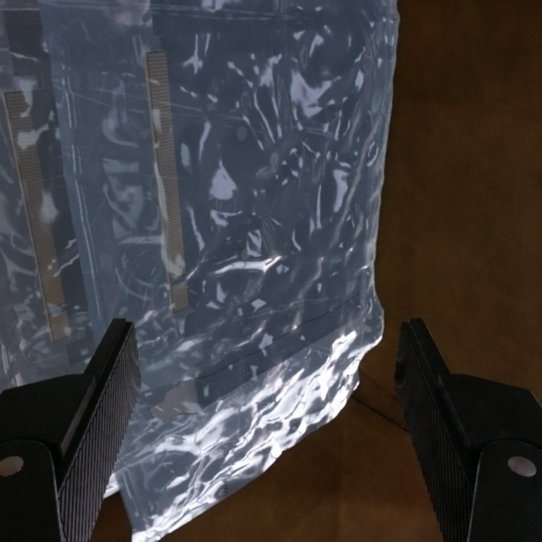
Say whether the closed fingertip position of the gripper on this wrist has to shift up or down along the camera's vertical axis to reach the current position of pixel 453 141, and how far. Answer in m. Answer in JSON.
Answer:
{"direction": "up", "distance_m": 0.073}

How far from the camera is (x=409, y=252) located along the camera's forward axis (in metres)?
0.266

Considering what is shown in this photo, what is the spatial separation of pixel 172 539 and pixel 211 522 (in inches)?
0.73

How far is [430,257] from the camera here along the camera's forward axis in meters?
0.258

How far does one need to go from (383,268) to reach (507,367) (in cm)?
7.5

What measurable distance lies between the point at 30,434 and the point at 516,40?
0.207 m

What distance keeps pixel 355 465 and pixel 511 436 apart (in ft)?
0.668

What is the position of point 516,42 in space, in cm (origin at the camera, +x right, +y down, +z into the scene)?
(9.2, -8.5, 20.5)

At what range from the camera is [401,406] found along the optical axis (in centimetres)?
12.8

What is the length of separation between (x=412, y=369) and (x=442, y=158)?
0.482ft

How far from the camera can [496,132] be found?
219mm

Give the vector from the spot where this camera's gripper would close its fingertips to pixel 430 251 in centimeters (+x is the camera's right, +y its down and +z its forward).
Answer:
(7.6, -2.7, 11.9)

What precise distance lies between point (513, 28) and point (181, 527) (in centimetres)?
24.7

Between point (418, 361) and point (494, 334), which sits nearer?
point (418, 361)

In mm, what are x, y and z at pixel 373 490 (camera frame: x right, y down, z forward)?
(49, 107, 266)

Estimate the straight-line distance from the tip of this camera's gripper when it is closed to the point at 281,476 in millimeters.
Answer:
160

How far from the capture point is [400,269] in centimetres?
27.3

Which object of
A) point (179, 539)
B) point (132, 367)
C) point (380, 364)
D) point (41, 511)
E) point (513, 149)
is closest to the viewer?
point (41, 511)

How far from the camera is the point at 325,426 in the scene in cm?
30.6

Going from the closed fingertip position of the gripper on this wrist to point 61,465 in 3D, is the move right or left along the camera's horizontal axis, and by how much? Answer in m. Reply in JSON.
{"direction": "left", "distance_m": 0.033}

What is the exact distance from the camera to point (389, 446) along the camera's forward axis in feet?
0.960

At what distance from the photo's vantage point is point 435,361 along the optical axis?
0.113 meters

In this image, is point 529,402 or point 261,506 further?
point 261,506

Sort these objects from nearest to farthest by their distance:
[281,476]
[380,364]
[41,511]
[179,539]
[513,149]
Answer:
1. [41,511]
2. [513,149]
3. [179,539]
4. [281,476]
5. [380,364]

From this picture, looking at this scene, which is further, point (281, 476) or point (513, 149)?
point (281, 476)

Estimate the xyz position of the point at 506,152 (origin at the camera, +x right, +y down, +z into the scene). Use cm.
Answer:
(9.4, -4.7, 21.9)

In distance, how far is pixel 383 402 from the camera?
1.020 feet
